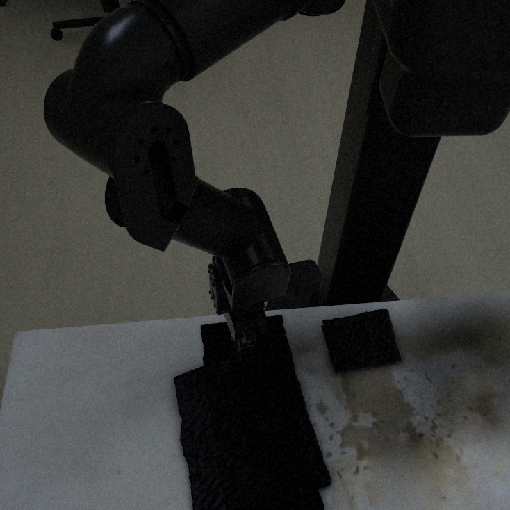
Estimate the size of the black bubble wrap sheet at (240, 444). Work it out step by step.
Actual size: about 25.3 cm
Opposite edges: (217, 361), (257, 503)
Size in pixels = sqrt((257 - 217)^2 + (503 - 361)^2) = 148 px
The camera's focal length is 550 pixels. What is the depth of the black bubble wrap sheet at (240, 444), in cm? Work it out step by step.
Depth = focal length * actual size / size in pixels = 550 * 25.3 / 148 = 94.0 cm
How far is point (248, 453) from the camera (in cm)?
90.1
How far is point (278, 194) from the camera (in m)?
2.305
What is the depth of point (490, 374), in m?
1.055
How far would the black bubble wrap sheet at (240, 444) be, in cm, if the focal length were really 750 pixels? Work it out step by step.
Depth = focal length * actual size / size in pixels = 750 * 25.3 / 148 = 128.2 cm
